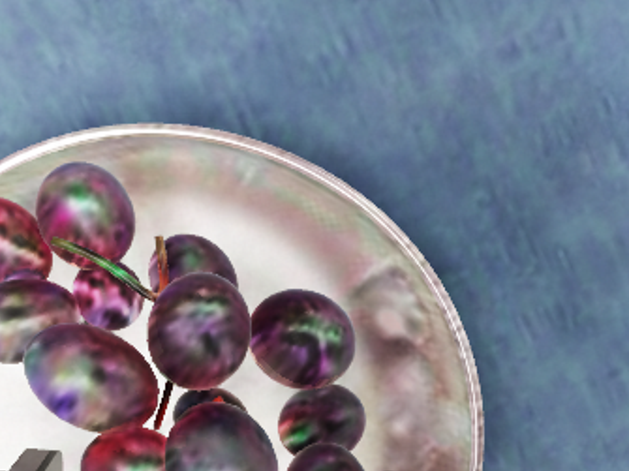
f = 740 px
| the surface at x=241, y=376 observed depth | 16.9 cm. |
| the surface at x=201, y=460 depth value | 10.4 cm. |
| line length the surface at x=449, y=468 to the surface at x=588, y=280 | 5.3 cm. |
| depth reading for the surface at x=588, y=280 | 17.7 cm. |
